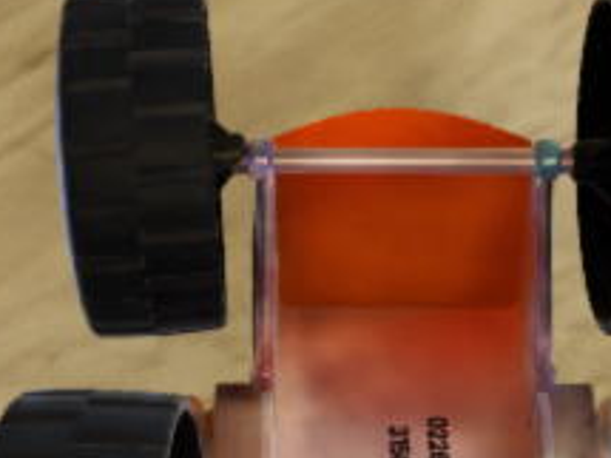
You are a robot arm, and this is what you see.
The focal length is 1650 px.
Prompt: depth of the orange toy car located at (390, 254)
Response: 5.4 inches, roughly.

Prompt: distance camera point (598, 78)
Response: I'd say 5.4 inches.

Prompt: distance from camera to point (41, 98)?
Response: Maybe 7.5 inches.

Prompt: So how far away from us is point (18, 408) in this picture?
Response: Somewhere near 3.8 inches.

Prompt: How far back from point (308, 137) is point (410, 98) along the optical axis?
Response: 2.4 inches.

Prompt: Compute the depth of point (262, 288) in camera coordinates.
Response: Looks like 5.0 inches.

Prompt: How far away does point (83, 126) sit from the point where this was shot?
Response: It's roughly 4.5 inches from the lens.

